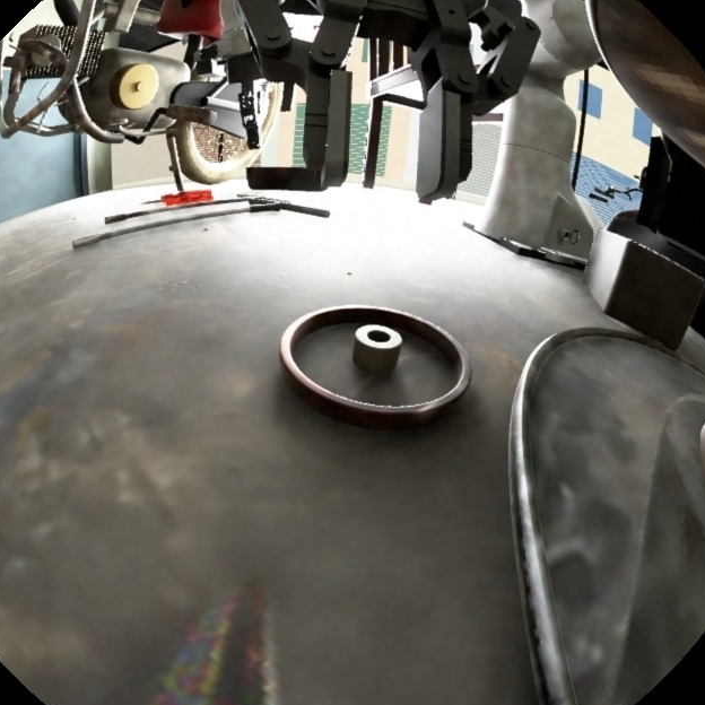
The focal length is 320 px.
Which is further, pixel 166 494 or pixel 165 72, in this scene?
pixel 165 72

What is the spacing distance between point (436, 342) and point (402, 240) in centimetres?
21.7

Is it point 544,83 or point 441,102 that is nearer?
point 441,102

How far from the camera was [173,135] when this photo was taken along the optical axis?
2.159 ft

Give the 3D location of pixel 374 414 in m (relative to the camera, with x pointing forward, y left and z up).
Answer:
(0.084, -0.006, -0.017)

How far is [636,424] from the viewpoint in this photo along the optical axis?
0.223ft

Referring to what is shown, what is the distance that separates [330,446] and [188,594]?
0.168 ft

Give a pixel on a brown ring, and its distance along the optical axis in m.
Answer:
(360, 417), 0.085 m

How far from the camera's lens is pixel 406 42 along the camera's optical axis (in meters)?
0.083

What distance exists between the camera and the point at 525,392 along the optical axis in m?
0.074

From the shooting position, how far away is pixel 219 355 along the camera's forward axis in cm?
11.0

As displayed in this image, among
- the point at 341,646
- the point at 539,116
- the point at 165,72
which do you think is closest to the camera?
the point at 341,646

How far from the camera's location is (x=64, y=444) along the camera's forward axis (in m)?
0.063

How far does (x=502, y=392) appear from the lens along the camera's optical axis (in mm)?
109

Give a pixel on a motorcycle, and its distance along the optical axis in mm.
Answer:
[175,87], 498 mm

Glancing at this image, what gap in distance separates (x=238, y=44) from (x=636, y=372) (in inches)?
23.15

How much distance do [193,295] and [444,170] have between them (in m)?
0.135

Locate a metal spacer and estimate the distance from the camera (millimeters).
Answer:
[379,359], 106 millimeters

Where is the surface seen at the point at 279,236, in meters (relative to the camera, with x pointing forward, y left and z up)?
(0.277, 0.067, 0.108)

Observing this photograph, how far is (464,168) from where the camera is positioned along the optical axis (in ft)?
0.293
